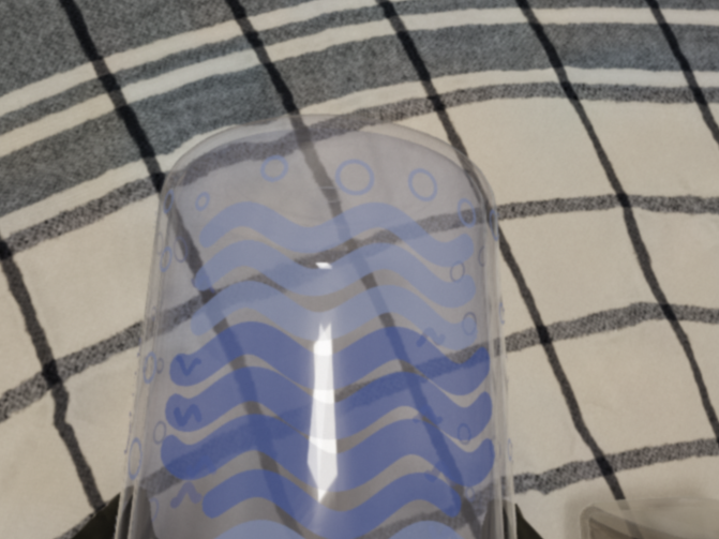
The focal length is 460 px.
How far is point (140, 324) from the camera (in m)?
0.17
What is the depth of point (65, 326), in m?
0.17
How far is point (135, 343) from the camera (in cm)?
17.2
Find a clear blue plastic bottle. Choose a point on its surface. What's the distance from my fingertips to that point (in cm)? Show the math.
Where the fingertips would meet: pixel (317, 513), depth ~ 9.4 cm
Clear blue plastic bottle: pixel (353, 275), depth ~ 6.3 cm
Forward = object depth - fingertip depth = 6.3 - 9.4 = -3.1 cm
Right of the fingertips ~ 0.6 cm
Down from the fingertips ~ -4.8 cm
Straight-line distance = sqrt(forward**2 + right**2 + down**2) = sqrt((-3.1)**2 + 0.6**2 + (-4.8)**2) = 5.7 cm
